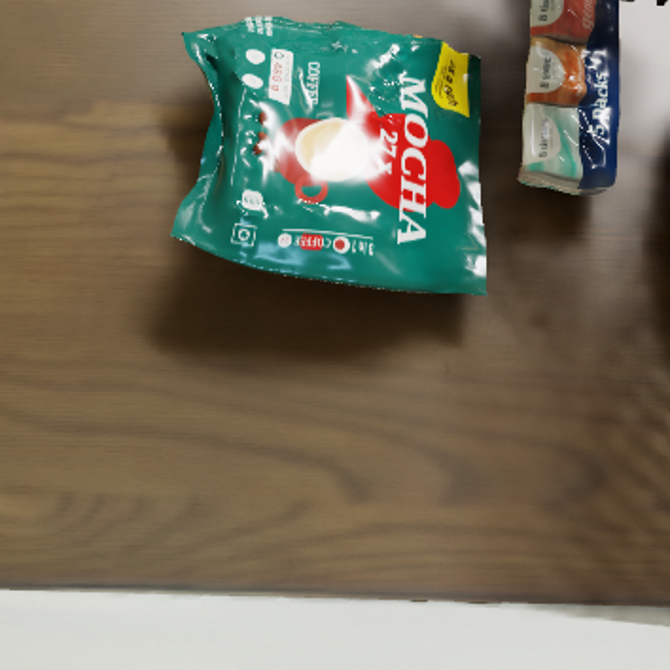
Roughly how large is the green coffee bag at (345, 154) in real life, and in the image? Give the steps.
Real size: about 19.8 cm
Edge pixels: (204, 145), (478, 163)
Size in pixels = sqrt((478 - 204)^2 + (163 - 145)^2) = 275 px
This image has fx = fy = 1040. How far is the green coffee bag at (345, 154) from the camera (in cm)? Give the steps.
Depth = focal length * real size / size in pixels = 1040 * 19.8 / 275 = 74.9 cm
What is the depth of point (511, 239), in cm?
77.5
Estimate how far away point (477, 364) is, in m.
0.752
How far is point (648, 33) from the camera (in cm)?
82.1
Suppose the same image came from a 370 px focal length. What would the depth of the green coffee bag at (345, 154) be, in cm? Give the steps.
Depth = focal length * real size / size in pixels = 370 * 19.8 / 275 = 26.6 cm
